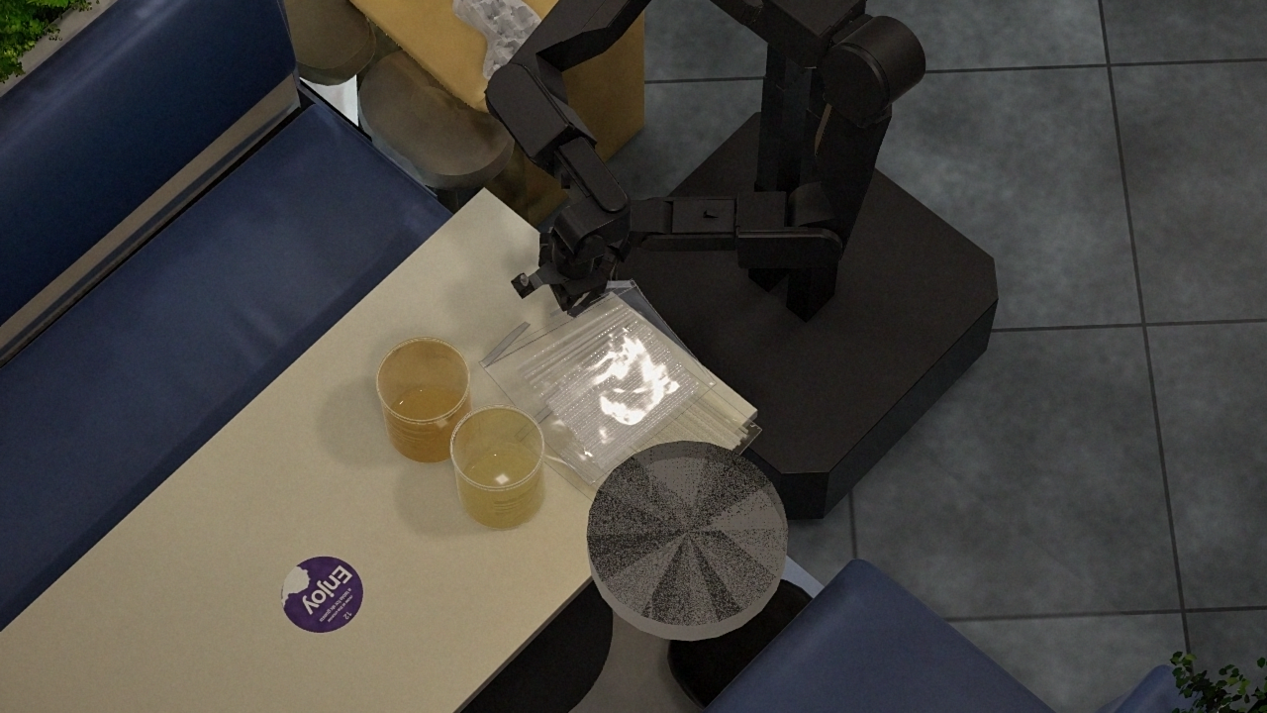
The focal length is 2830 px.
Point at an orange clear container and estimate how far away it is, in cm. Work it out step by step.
Pixel: (411, 393)
Endpoints: (419, 336), (429, 463)
Size in pixels = √((429 - 419)² + (463 - 336)²) = 127 px
Physical size ≈ 20.6 cm
Distance = focal length × physical size / size in pixels = 2830 × 20.6 / 127 = 459.0 cm
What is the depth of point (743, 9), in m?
4.151
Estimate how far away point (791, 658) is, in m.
4.623
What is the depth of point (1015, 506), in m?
5.367
